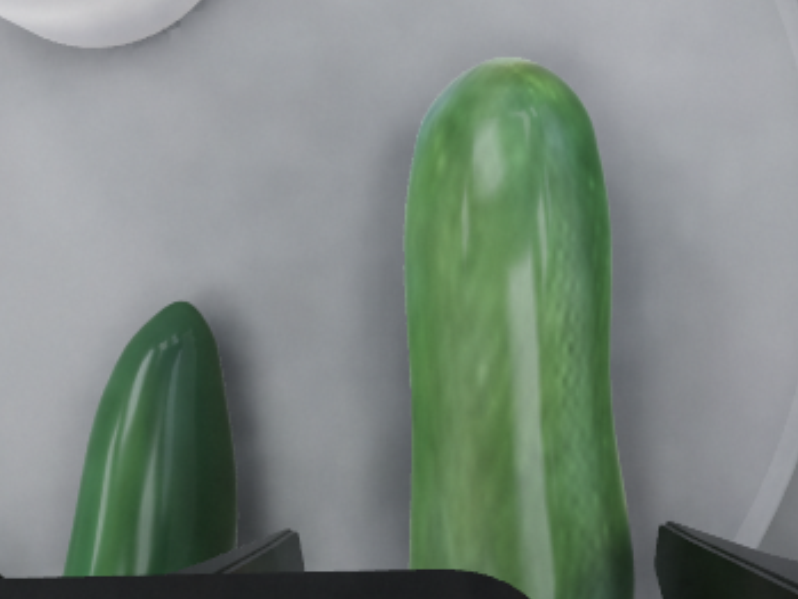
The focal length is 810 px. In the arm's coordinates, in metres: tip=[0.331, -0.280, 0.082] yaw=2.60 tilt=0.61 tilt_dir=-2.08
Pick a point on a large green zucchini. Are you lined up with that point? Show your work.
Large green zucchini: at (497, 195)
Going straight down, the gripper lands at: (479, 512)
Error right in the image ~ 0.006 m
Error up in the image ~ 0.064 m
Image right, in the arm's axes = (cos(yaw), sin(yaw)) = (cos(2.60), sin(2.60)) = (-0.857, 0.516)
Image up, in the arm's axes = (-sin(yaw), cos(yaw)) = (-0.516, -0.857)
Move = error right * image right + error up * image up = 0.006 * (-0.857, 0.516) + 0.064 * (-0.516, -0.857) = (-0.038, -0.052) m
Goal = tip + move = (0.331, -0.280) + (-0.038, -0.052) = (0.293, -0.332) m
Length of the move = sqrt((-0.038)**2 + (-0.052)**2) = 0.064 m
Lined up (within 0.02 m)? 0.064 >= 0.02, so no
